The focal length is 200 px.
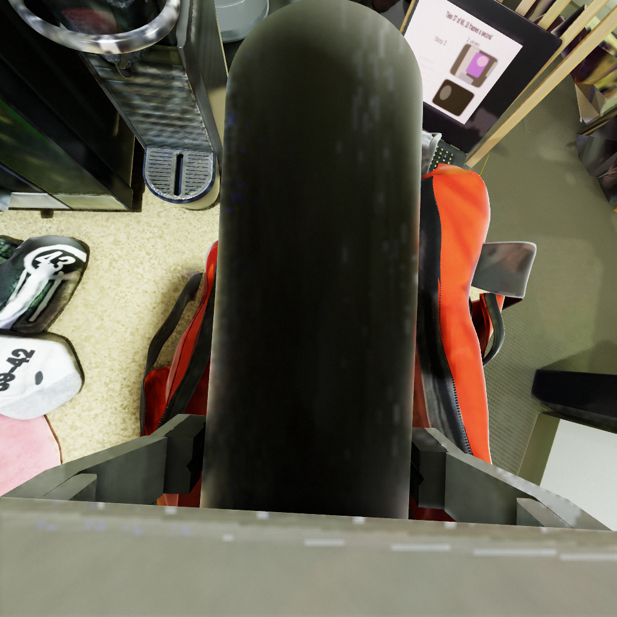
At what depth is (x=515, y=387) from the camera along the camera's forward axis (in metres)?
1.298

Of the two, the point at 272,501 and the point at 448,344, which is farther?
the point at 448,344

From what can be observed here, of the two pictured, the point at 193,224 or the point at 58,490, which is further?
the point at 193,224

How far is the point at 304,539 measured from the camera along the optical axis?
28 millimetres

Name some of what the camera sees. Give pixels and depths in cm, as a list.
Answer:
- black tumbler bottle (343, 238): 4.4 cm

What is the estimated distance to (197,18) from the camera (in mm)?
203

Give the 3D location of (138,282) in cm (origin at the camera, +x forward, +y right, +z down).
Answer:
(29.6, -25.7, -4.0)

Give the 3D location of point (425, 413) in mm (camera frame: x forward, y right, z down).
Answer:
(243, 144, 130)

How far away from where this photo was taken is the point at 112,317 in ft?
0.929

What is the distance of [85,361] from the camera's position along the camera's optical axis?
270 millimetres

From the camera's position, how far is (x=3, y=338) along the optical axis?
0.763 ft

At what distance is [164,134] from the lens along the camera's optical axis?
0.258m

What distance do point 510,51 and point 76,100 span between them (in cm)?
91.5

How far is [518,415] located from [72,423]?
6.632 feet

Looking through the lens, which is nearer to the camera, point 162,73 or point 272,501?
point 272,501

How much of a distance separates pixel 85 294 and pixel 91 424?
178 mm

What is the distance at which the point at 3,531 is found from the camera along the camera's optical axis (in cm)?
2.7

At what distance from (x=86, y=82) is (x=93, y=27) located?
124mm
